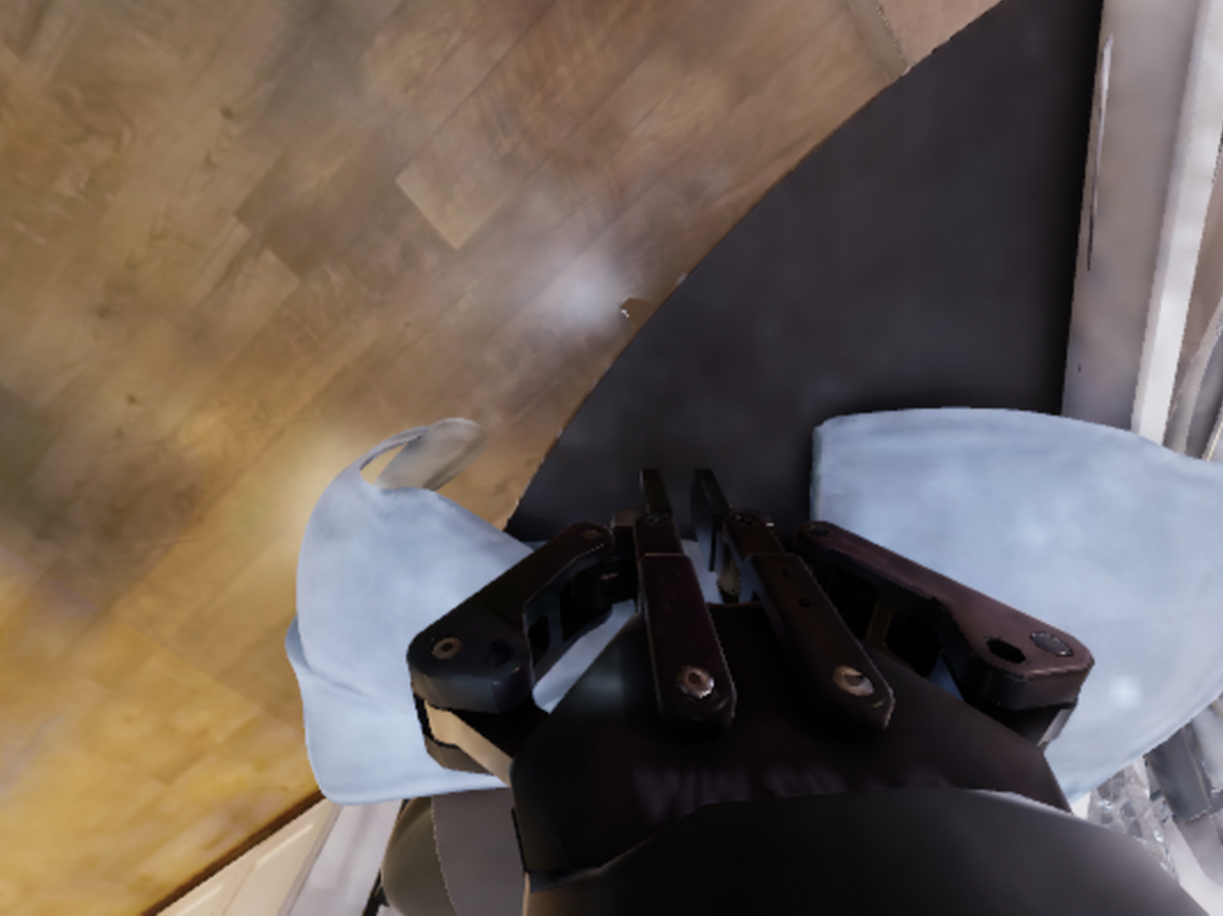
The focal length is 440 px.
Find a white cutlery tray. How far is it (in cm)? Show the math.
Position in the image: (1146, 148)
Edges: (1083, 198), (1204, 221)
Apparent span = √((1204 - 1083)² + (221 - 198)²) = 123 px
True span ≈ 3.9 cm
Depth = focal length × true span / apparent span = 440 × 3.9 / 123 = 14.0 cm
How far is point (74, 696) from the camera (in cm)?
119.7
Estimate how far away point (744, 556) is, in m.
0.11
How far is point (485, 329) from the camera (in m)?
0.87
